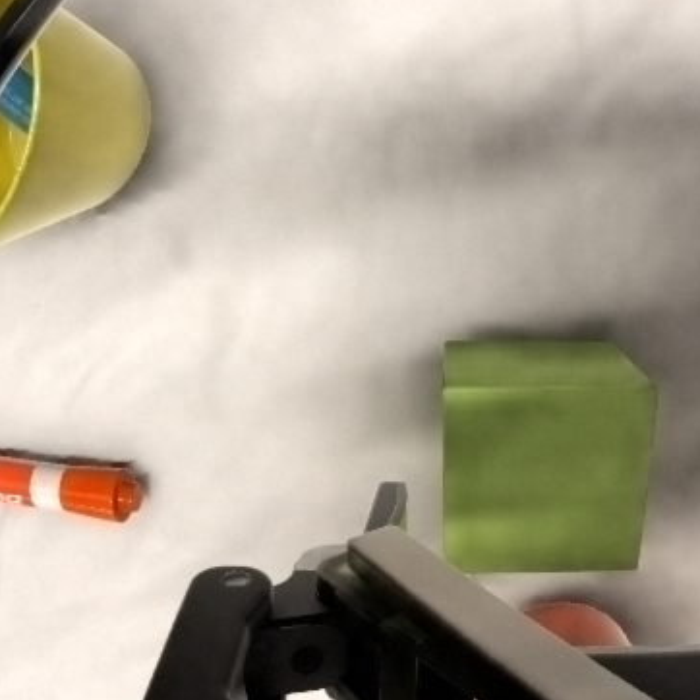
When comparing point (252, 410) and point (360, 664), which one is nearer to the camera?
point (360, 664)

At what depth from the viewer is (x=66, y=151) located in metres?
0.15

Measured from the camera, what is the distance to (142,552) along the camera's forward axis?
252 millimetres

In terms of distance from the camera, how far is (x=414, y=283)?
215mm

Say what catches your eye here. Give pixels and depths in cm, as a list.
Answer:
- green cube (538, 414): 16.6 cm
- red marker (31, 474): 23.3 cm

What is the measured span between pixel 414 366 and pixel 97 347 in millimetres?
110

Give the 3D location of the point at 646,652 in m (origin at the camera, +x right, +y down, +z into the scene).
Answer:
(0.043, 0.045, 0.089)

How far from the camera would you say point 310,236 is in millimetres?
216

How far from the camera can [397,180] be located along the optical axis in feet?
0.69

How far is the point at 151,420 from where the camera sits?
23.8cm

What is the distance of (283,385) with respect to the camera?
0.23 metres

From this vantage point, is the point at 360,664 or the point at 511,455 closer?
the point at 360,664

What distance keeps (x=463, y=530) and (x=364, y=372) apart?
68 mm

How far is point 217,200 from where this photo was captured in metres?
0.22

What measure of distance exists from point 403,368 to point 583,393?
2.82 inches

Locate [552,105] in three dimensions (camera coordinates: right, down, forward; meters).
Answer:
(0.059, -0.075, 0.197)

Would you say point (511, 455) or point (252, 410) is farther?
point (252, 410)

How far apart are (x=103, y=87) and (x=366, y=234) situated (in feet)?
0.30
